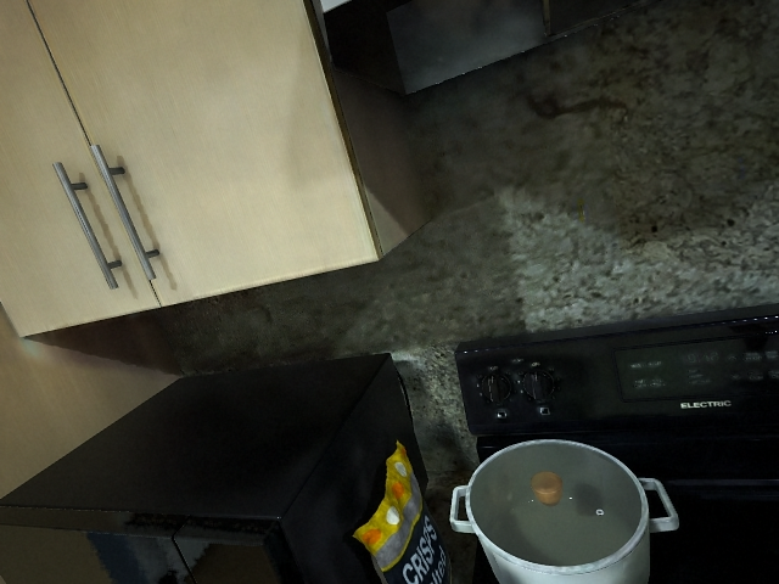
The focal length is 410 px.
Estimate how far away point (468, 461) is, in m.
0.962
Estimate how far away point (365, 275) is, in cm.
88.7
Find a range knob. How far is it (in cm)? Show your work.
Pixel: (498, 391)
Edges: (485, 376), (506, 397)
Apparent span = sqrt((506 - 485)**2 + (397 - 376)**2) = 30 px
Real span ~ 5.1 cm
Depth = focal length * real span / apparent span = 410 * 5.1 / 30 = 69.7 cm
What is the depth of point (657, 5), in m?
0.597
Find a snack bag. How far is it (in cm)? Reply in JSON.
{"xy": [419, 550], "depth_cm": 59.0}
